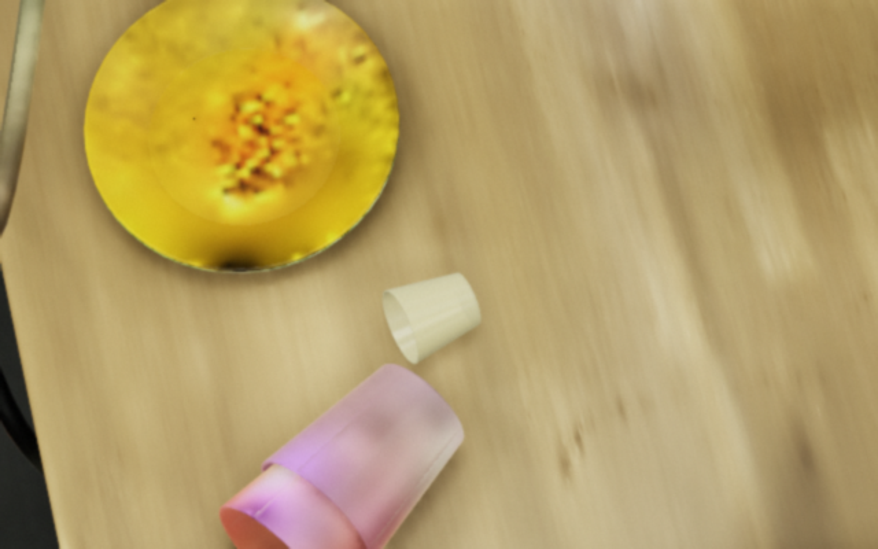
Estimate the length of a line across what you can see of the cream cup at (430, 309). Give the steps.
True span ≈ 3.6 cm
Edge pixels: (417, 283), (448, 344)
Span in the image = √((448 - 417)² + (344 - 283)²) = 68 px
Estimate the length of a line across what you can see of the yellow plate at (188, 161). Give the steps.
True span ≈ 17.0 cm
Edge pixels: (84, 135), (399, 135)
Span in the image = 399 - 84 = 315 px
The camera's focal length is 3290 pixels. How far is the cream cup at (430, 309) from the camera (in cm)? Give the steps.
Distance = focal length × true span / span in the image = 3290 × 3.6 / 68 = 174.2 cm
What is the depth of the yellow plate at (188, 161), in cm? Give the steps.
Distance = focal length × true span / span in the image = 3290 × 17.0 / 315 = 177.6 cm
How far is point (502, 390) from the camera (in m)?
1.74
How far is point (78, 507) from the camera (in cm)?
172.0
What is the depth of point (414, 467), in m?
1.67
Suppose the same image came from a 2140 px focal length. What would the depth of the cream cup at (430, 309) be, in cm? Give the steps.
Distance = focal length × true span / span in the image = 2140 × 3.6 / 68 = 113.3 cm
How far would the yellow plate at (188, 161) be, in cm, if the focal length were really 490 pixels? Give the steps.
Distance = focal length × true span / span in the image = 490 × 17.0 / 315 = 26.4 cm
